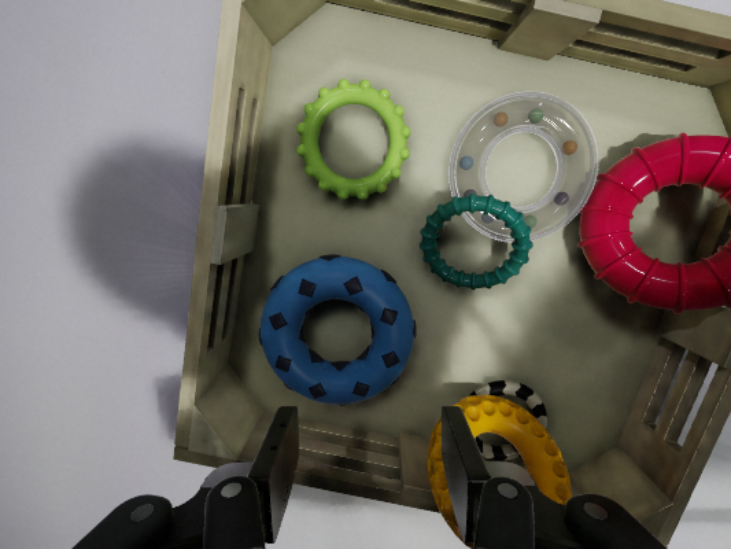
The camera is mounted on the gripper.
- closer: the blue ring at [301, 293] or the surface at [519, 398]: the blue ring at [301, 293]
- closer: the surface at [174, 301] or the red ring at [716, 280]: the red ring at [716, 280]
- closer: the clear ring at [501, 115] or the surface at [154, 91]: the clear ring at [501, 115]
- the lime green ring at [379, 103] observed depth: 8.1in
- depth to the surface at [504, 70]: 8.2in
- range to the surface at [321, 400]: 9.0in
